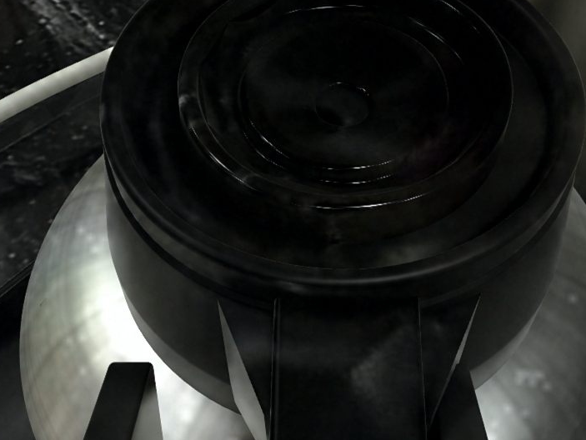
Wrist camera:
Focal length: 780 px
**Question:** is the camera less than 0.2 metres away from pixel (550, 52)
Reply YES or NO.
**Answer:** YES.

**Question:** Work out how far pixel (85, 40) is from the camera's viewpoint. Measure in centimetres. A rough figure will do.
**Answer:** Around 42 centimetres.

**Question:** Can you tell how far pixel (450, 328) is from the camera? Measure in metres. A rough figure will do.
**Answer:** Around 0.13 metres.

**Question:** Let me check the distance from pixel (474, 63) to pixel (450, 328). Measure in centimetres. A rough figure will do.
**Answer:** Around 5 centimetres.

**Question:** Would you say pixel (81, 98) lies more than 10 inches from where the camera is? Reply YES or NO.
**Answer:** YES.

